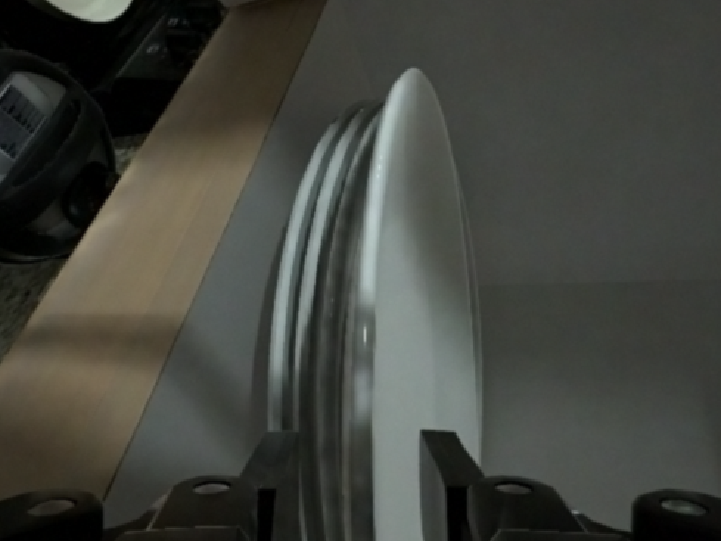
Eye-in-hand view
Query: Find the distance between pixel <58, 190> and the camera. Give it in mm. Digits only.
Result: 541
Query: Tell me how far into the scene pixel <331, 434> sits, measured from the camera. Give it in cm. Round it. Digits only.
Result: 15
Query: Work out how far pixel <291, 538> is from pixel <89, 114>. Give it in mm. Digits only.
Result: 593
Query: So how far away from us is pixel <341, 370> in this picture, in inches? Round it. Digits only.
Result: 6
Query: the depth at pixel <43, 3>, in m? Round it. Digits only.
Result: 0.70
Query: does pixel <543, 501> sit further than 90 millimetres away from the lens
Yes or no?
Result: no
